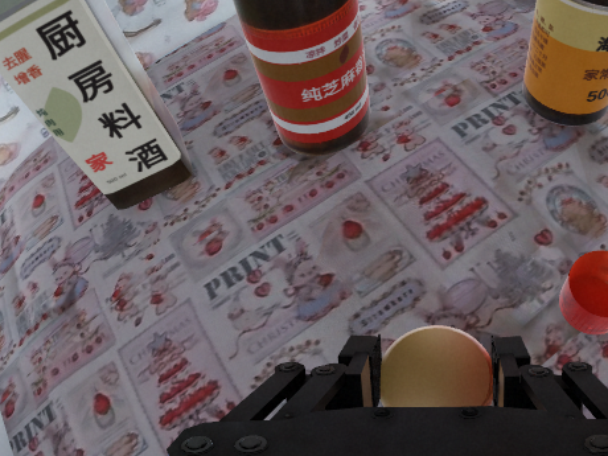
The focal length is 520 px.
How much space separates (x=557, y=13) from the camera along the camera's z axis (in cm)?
23.0

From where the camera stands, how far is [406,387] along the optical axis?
13.9 cm

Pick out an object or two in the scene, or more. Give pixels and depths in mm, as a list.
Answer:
- yellow-labeled sauce bottle [592,24]: 218 mm
- clear cooking wine bottle [61,29]: 223 mm

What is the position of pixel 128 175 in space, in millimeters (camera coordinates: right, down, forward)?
(-113, -33, 319)

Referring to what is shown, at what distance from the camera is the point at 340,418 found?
92mm

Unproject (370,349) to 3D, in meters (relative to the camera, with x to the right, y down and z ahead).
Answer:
(0.017, 0.032, 0.134)

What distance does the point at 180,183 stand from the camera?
34.2cm

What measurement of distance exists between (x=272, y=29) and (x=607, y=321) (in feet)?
0.692

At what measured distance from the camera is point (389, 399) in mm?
138

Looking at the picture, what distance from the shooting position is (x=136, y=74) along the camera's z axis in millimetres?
283

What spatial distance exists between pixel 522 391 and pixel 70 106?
257 mm

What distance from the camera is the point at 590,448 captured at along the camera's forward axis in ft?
0.223

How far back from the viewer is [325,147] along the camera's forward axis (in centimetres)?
31.6

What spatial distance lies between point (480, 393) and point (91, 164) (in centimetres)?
26.0
